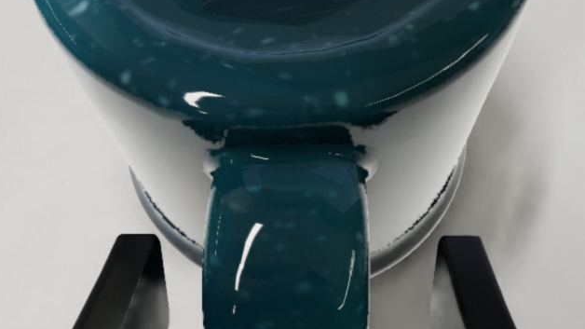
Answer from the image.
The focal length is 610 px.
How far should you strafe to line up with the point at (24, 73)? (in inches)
3.7 in to the left or so.
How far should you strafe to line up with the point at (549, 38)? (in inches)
3.3 in to the right or so.
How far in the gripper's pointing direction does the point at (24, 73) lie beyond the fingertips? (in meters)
Still 0.097 m.
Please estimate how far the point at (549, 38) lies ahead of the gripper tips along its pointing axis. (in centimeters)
10.8 cm.
